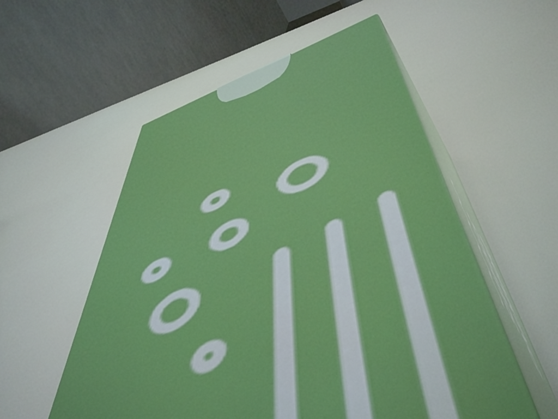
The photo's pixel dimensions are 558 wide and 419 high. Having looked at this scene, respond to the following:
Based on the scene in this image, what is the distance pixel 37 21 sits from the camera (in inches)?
60.57

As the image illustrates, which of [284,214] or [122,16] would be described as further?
[122,16]

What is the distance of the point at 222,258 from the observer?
0.123m

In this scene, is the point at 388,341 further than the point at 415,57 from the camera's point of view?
No

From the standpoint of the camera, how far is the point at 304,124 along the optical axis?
5.82 inches

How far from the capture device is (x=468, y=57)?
242 millimetres

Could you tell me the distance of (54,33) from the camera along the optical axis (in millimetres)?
1579

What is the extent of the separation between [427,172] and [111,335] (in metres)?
0.063

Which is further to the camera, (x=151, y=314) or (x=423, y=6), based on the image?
(x=423, y=6)

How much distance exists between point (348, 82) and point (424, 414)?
92 millimetres

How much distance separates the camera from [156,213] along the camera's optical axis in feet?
0.487

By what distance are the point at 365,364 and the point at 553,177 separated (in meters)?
0.108

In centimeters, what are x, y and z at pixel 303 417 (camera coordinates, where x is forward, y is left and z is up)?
(8.6, -0.3, -2.7)

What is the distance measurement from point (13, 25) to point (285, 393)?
155.0 cm

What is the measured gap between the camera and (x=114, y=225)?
0.154 meters

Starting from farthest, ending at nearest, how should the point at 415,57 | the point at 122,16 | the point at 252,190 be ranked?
1. the point at 122,16
2. the point at 415,57
3. the point at 252,190

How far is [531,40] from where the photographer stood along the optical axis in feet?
0.756

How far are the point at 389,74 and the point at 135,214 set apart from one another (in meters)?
0.065

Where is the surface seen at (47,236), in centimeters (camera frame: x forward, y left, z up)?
(29.7, 10.3, -1.2)

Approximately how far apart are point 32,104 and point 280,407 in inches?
58.26

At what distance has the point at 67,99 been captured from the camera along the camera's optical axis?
5.100 ft

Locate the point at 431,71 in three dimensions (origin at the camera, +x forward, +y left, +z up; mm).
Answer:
(247, -56, 51)

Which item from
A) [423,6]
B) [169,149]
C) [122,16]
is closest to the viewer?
[169,149]
